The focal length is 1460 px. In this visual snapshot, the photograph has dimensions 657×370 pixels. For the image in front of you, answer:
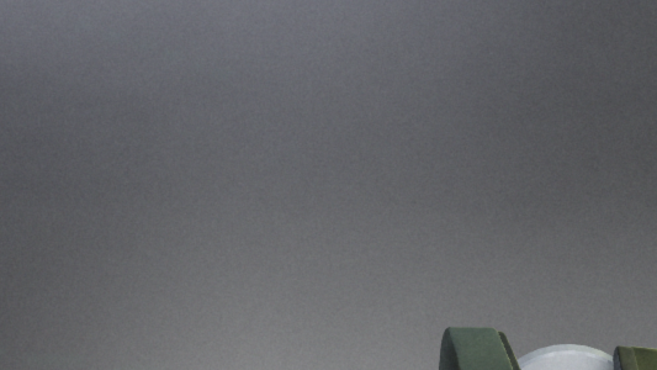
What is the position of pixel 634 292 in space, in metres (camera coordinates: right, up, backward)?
(0.058, -0.020, -0.277)

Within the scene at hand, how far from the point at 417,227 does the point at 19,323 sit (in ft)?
0.263

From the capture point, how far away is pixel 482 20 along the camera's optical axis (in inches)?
10.30

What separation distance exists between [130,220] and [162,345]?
27 mm

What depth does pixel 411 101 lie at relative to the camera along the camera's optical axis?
26.7 cm

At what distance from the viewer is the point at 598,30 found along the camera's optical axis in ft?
0.857

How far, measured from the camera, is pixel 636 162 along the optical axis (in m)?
0.269

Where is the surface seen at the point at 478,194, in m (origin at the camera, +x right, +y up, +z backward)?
(0.028, -0.002, -0.272)

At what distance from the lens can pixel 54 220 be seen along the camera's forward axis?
0.909 feet

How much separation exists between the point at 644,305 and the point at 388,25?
73 mm

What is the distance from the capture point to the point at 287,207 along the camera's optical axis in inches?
10.80

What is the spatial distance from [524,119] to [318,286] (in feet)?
0.166

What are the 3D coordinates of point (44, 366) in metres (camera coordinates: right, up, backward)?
(-0.056, -0.036, -0.287)

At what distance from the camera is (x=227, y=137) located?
270mm

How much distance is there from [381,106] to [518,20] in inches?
1.15

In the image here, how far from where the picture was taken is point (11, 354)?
286 mm

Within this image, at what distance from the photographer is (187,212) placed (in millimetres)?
275
